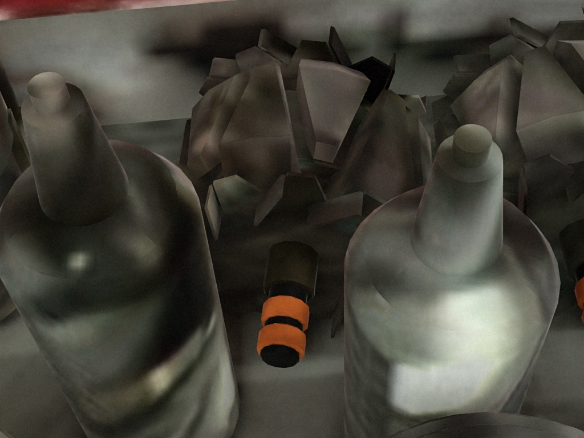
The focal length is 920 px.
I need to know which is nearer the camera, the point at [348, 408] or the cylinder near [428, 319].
the cylinder near [428, 319]
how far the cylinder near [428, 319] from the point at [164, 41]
around 19.1cm
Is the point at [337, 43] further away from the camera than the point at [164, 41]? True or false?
false
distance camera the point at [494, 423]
around 17.6cm
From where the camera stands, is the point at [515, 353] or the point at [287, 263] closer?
the point at [515, 353]
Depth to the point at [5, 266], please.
around 22.5cm
